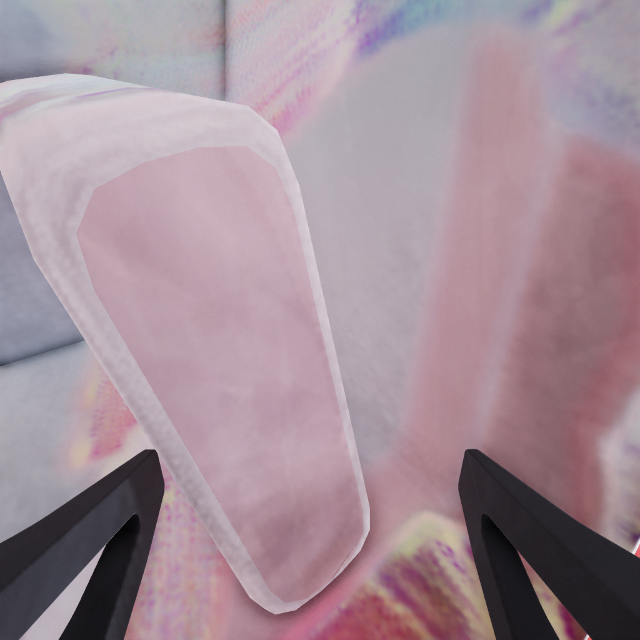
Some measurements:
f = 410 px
Query: What's the depth of the point at <438, 149> in this frame in millimetres? Leave out the unit.
Result: 120
Query: Which of the pink tapered block at <145, 187> or the point at <66, 324> is the shorter distance from the camera?
Result: pink tapered block at <145, 187>
Query: Distance from camera: which is greater, the point at <320, 87> or the point at <207, 212>?
Result: point at <320, 87>
Query: I want to know how far the point at <200, 144> is from the camera. Give it in millimetres. Leave out the unit.
Result: 67
